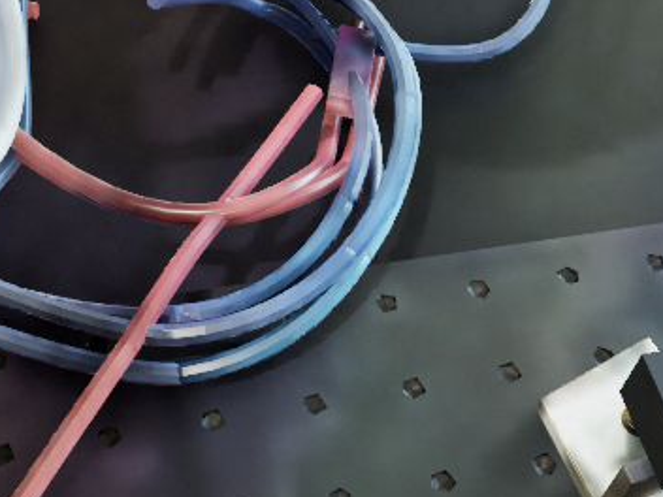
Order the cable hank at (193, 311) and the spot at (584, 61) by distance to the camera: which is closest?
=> the cable hank at (193, 311)
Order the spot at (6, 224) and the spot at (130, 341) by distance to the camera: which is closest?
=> the spot at (130, 341)
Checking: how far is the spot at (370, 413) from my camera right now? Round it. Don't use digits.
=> twenty-nine centimetres
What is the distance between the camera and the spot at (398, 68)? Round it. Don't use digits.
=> thirty-three centimetres
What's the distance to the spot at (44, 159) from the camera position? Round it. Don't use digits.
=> thirty-one centimetres
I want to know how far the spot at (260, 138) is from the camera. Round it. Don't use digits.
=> thirty-five centimetres
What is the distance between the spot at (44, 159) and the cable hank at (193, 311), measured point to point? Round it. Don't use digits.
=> seven centimetres
